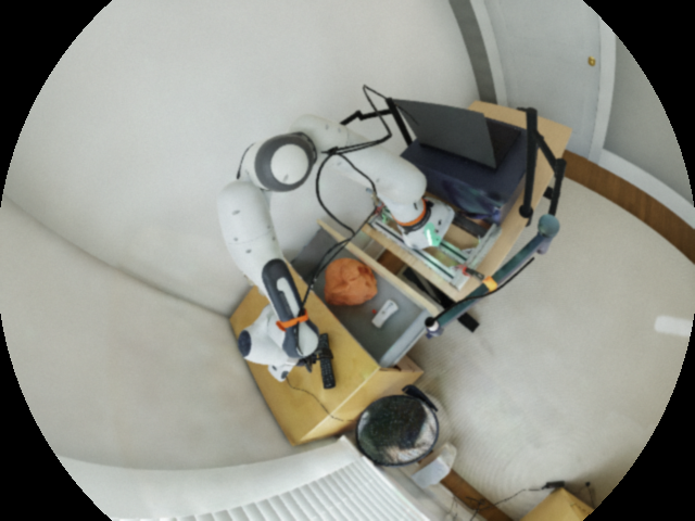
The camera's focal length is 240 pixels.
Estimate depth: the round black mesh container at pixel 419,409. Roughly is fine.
89 centimetres
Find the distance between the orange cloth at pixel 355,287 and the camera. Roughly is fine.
103 centimetres
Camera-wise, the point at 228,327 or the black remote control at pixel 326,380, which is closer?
the black remote control at pixel 326,380
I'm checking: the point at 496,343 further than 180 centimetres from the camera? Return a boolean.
false
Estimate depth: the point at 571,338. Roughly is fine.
91 centimetres
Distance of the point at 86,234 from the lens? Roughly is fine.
61 centimetres
